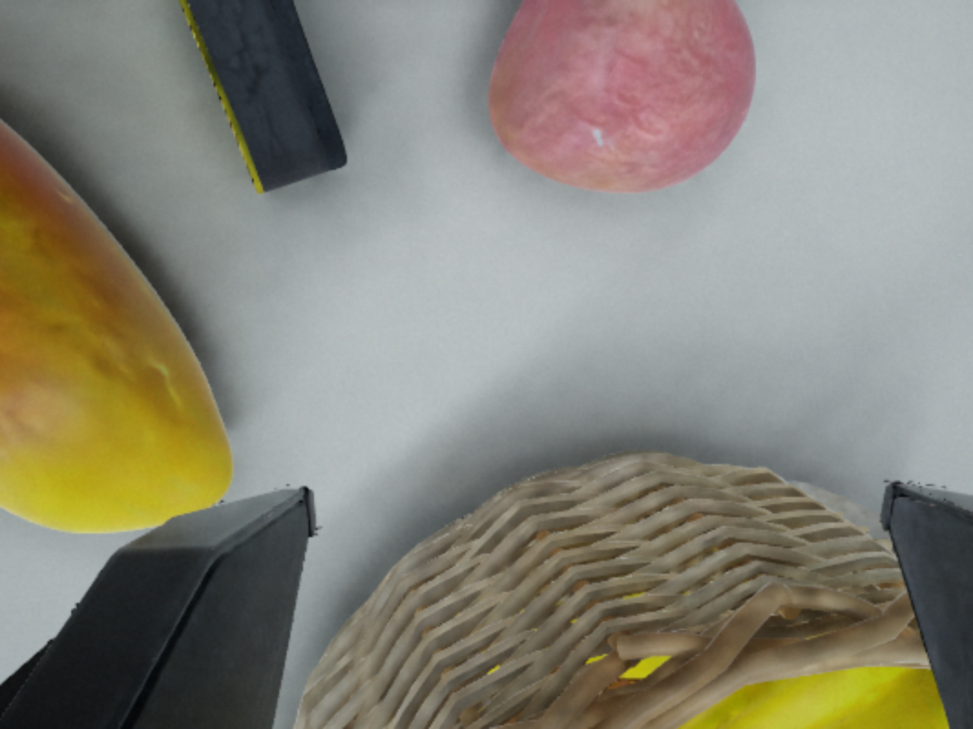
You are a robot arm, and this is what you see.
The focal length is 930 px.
What's the spacing between the jaw tips and the spot at x=815, y=267? 7.5 inches
vertical gripper-frame offset to the spot at x=329, y=55? Up by 1.2 inches
I'm aiming for the spot at x=318, y=357: left or right from here? Left
Tell me the along-axis distance from the gripper's tips to the spot at x=329, y=55. 5.7 inches
In this picture, the spot at x=329, y=55 is left of the gripper or right? Left
Along the gripper's pointing direction, how far is the fingertip plane from the spot at x=318, y=357? 5.0 inches
